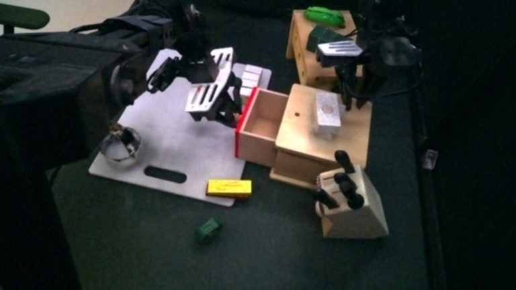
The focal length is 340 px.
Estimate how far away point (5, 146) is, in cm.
15.6
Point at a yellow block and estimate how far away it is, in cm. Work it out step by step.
Pixel: (244, 186)
Edges: (208, 187), (251, 187)
Size in pixels = 251 - 208 = 43 px
Physical size ≈ 7.5 cm
Distance from the camera = focal length · physical size / size in pixels = 340 · 7.5 / 43 = 59.3 cm
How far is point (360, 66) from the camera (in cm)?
64.3
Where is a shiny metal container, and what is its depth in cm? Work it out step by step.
Pixel: (117, 133)
Edges: (114, 167), (131, 128)
Size in pixels = √((131 - 114)² + (167 - 128)²) = 43 px
Physical size ≈ 8.0 cm
Distance from the camera = focal length · physical size / size in pixels = 340 · 8.0 / 43 = 63.3 cm
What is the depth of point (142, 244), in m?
0.551
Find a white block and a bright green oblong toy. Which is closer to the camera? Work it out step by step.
White block: at (323, 113), depth ≈ 53.7 cm
Bright green oblong toy: at (310, 17), depth ≈ 69.7 cm
Depths: 53.7 < 69.7
Closer to the camera: white block
